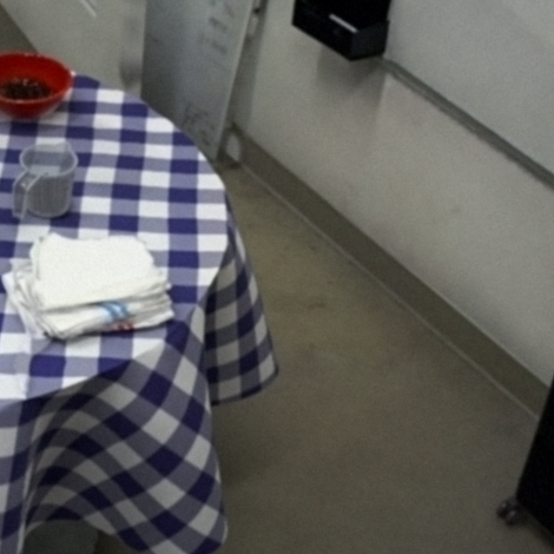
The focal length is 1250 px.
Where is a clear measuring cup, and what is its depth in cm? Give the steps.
Pixel: (39, 185)
Opposite edges: (45, 144), (45, 217)
Size in pixels = 217 − 144 = 73 px
Real size ≈ 11.2 cm
Distance = focal length × real size / size in pixels = 1250 × 11.2 / 73 = 191.8 cm
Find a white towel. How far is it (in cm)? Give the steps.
Pixel: (84, 285)
Opposite edges: (32, 276), (151, 256)
Size in pixels = √((151 − 32)² + (276 − 256)²) = 121 px
Real size ≈ 17.7 cm
Distance = focal length × real size / size in pixels = 1250 × 17.7 / 121 = 182.9 cm
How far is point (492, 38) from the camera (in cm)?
253.5
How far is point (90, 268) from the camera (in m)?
1.74
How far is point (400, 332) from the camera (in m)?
2.95
